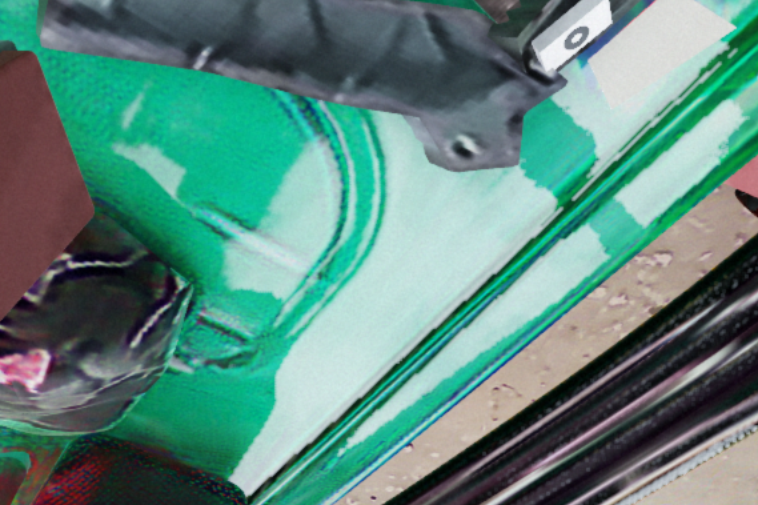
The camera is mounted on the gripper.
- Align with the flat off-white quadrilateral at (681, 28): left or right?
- right
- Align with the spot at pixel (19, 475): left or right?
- left
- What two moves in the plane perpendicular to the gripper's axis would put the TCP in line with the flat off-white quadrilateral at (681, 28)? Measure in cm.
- right: 6.5 cm and down: 1.4 cm
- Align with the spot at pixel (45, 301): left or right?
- left
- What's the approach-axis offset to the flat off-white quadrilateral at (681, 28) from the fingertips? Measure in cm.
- 8.9 cm
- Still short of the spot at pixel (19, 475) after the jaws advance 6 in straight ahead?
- nope
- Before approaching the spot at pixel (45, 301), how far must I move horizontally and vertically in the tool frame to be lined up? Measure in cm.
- left: 10.9 cm and down: 7.9 cm
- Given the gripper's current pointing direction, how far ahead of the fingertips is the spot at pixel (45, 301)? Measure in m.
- 0.055 m
